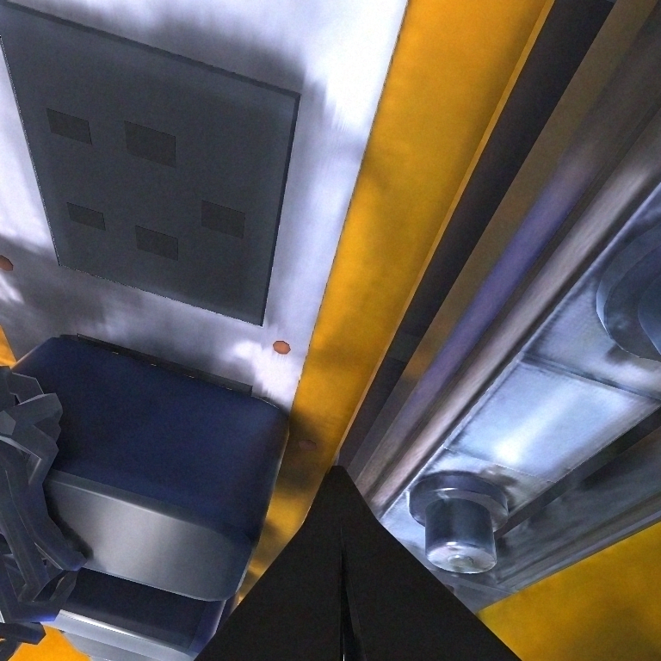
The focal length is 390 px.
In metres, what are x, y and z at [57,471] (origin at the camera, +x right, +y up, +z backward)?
(-0.044, -0.023, -0.063)

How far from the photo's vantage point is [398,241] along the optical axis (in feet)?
0.193

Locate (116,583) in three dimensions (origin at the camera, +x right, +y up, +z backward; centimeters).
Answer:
(-5.6, -6.6, -10.3)

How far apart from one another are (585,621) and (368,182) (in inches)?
9.85

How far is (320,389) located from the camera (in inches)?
3.28

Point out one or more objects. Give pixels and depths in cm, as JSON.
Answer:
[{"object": "metal cylinder", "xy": [458, 540], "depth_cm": 30.6}]

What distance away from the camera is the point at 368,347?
0.073m

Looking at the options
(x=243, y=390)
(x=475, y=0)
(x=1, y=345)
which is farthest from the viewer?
(x=1, y=345)

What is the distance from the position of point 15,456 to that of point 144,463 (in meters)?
0.018

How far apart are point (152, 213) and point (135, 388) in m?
0.036

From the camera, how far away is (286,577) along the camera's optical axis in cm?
6.2

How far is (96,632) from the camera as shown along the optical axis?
4.18 inches

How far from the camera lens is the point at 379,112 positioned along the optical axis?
0.048m

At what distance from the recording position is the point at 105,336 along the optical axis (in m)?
0.084

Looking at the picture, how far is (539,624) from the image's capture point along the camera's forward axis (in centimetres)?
22.4

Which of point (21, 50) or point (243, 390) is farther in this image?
point (243, 390)

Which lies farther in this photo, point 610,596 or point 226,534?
point 610,596
